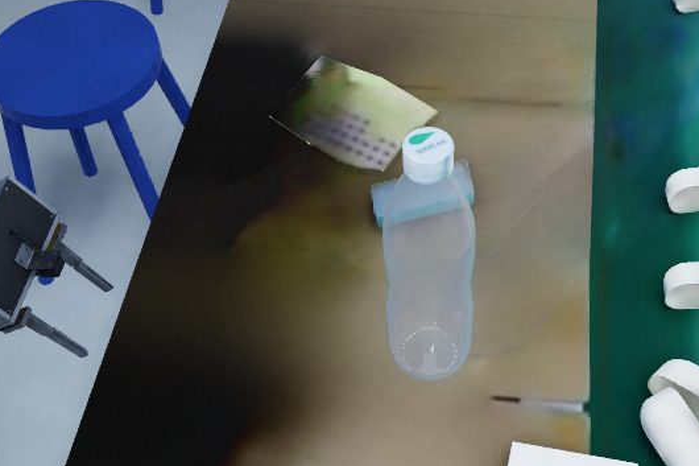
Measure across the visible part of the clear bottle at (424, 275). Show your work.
True size ≈ 6.8 cm
Endpoints: (386, 275), (472, 275)
Apparent size = 472 − 386 = 86 px
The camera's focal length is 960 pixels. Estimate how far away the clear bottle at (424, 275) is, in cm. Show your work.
Distance = focal length × true size ÷ apparent size = 960 × 6.8 ÷ 86 = 75.9 cm
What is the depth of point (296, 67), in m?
1.126
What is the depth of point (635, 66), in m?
1.126
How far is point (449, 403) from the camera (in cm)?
86.3
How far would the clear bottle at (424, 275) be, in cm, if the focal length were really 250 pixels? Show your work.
Distance = focal length × true size ÷ apparent size = 250 × 6.8 ÷ 86 = 19.8 cm
